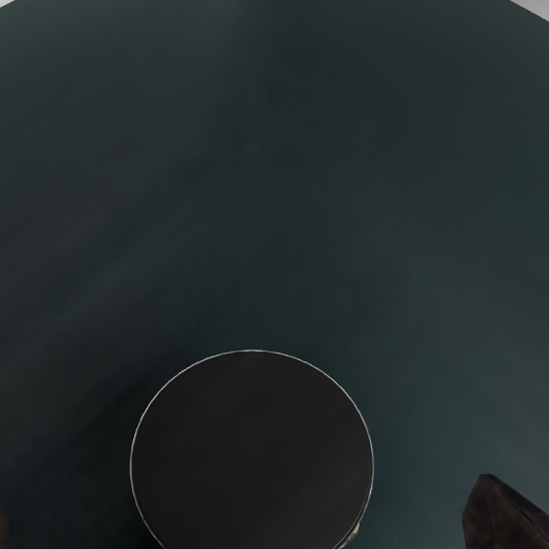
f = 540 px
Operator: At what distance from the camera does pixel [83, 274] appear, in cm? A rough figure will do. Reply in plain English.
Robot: Roughly 23cm from the viewpoint.
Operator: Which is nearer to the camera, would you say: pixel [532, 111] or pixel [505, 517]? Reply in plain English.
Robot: Pixel [505, 517] is nearer.
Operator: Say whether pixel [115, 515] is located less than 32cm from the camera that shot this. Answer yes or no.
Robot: yes
